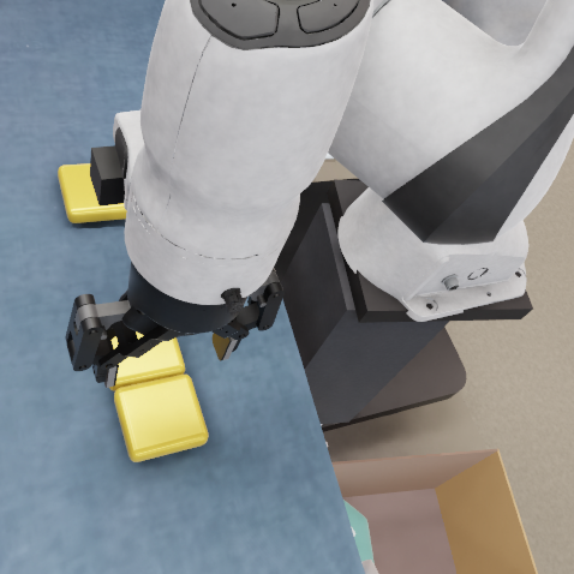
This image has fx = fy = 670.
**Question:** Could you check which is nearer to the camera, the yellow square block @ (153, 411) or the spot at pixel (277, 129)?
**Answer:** The spot at pixel (277, 129).

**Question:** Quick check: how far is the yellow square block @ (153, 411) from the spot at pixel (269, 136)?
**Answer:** 0.358 metres.

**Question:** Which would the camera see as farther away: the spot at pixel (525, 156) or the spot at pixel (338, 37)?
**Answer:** The spot at pixel (525, 156).

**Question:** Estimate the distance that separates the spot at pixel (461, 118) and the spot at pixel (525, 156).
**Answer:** 0.033 metres.

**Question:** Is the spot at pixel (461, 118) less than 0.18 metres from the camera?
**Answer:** Nope.

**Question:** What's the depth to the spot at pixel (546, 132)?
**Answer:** 0.297 metres.

